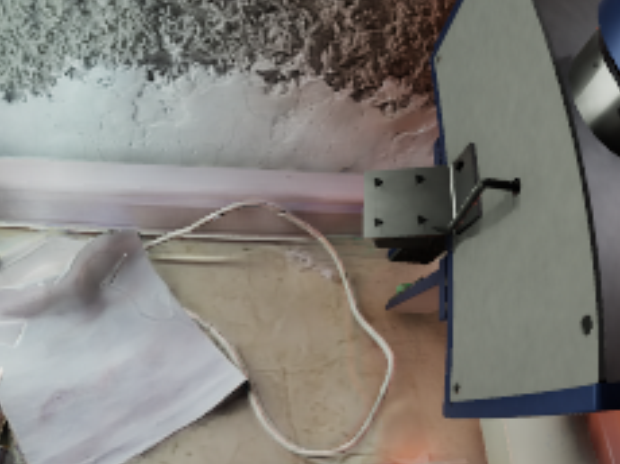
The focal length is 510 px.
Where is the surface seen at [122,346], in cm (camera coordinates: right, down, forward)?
(-8.9, 5.8, 23.0)

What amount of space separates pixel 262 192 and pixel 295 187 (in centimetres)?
1.9

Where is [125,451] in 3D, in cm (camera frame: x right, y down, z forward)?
(-7.7, 10.1, 20.2)

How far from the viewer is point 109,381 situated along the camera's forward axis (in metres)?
0.22

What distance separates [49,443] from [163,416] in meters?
0.05

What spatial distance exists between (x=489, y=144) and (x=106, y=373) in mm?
190

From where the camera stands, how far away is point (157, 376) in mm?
229

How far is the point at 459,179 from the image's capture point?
7.03 inches

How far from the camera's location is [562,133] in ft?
0.39

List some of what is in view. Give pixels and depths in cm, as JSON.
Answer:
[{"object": "unlit tube lamp", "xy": [28, 195], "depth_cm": 24.6}, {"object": "white cloth", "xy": [55, 343], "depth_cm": 22.2}]

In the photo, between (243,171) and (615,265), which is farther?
(243,171)

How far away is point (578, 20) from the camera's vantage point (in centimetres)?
13.1

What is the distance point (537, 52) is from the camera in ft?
0.42

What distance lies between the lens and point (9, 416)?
186mm

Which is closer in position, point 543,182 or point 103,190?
point 543,182

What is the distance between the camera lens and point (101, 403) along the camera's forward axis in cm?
21.0

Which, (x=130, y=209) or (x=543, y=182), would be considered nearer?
(x=543, y=182)
